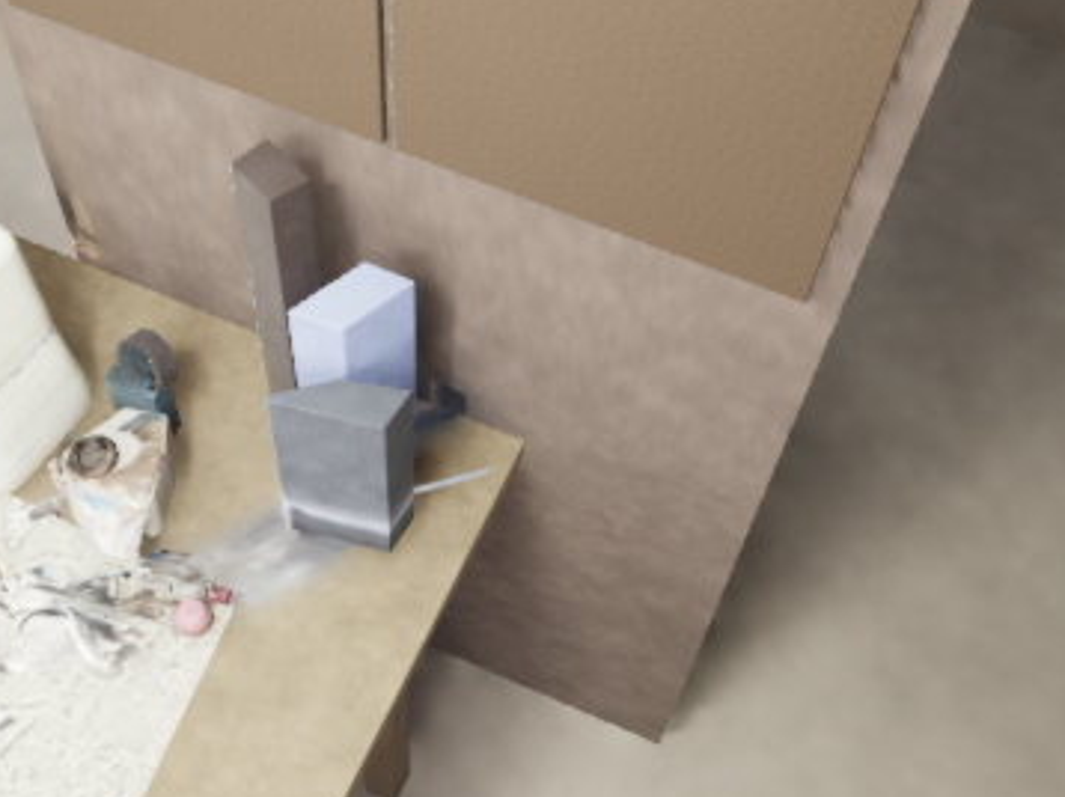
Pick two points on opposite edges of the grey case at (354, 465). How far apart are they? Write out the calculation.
True size ≈ 13.2 cm
Edges: (276, 465), (412, 465)
Size in the image = 412 − 276 = 136 px
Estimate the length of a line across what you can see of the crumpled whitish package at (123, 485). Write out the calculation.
True size ≈ 12.1 cm
Edges: (77, 521), (175, 447)
Size in the image = √((175 − 77)² + (521 − 447)²) = 123 px
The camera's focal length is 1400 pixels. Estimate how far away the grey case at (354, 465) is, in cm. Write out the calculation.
Depth = focal length × true size ÷ size in the image = 1400 × 13.2 ÷ 136 = 135.9 cm
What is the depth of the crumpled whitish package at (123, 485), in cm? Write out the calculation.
Depth = focal length × true size ÷ size in the image = 1400 × 12.1 ÷ 123 = 137.7 cm
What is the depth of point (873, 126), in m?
1.016
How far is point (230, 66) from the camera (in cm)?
125.1
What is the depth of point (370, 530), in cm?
144.7
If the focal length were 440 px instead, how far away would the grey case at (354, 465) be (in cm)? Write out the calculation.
Depth = focal length × true size ÷ size in the image = 440 × 13.2 ÷ 136 = 42.7 cm
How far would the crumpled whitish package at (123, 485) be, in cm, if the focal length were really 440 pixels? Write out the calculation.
Depth = focal length × true size ÷ size in the image = 440 × 12.1 ÷ 123 = 43.3 cm
